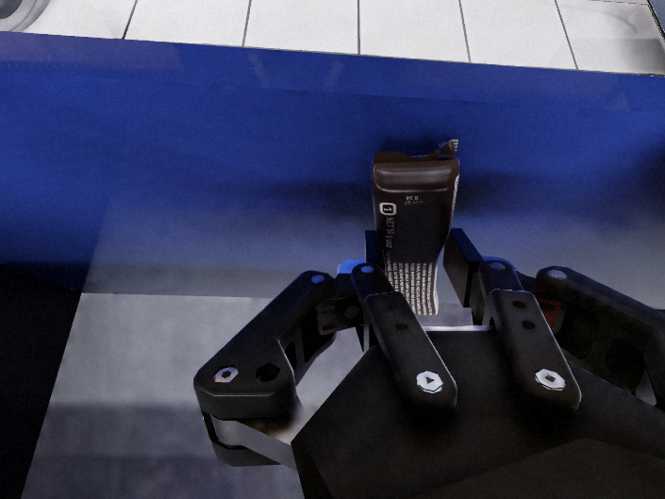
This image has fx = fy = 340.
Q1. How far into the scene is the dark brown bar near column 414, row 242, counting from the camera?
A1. 6.0in

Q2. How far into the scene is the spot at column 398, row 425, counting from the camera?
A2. 2.8in

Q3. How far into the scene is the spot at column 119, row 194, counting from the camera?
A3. 7.4in

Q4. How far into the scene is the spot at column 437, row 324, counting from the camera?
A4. 16.5in

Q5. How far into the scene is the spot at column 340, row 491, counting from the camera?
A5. 2.4in

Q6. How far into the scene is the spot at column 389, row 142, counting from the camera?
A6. 5.5in

